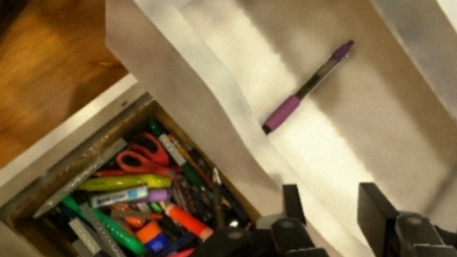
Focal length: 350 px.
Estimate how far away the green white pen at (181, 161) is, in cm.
45.1
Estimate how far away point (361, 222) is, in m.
0.16
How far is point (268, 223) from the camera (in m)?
0.14
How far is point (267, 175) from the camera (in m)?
0.22
